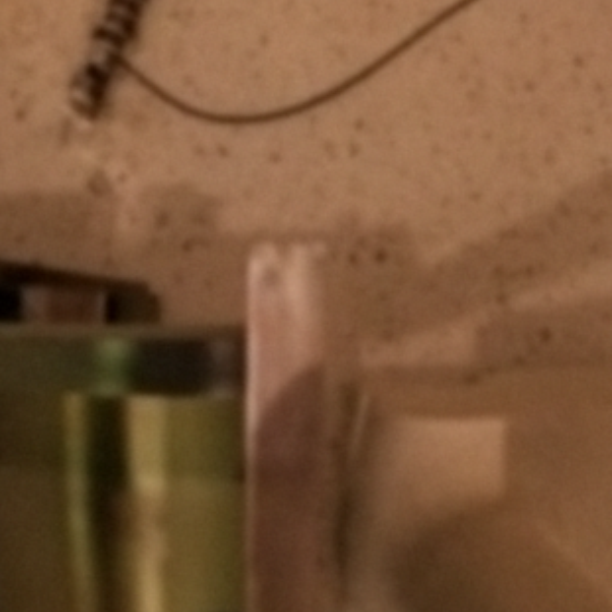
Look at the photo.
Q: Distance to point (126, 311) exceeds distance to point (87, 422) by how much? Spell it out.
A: Three hundred sixty-four millimetres
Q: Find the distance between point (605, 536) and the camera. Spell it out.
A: Six hundred two millimetres
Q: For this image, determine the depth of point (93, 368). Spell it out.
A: One hundred fifty-six millimetres
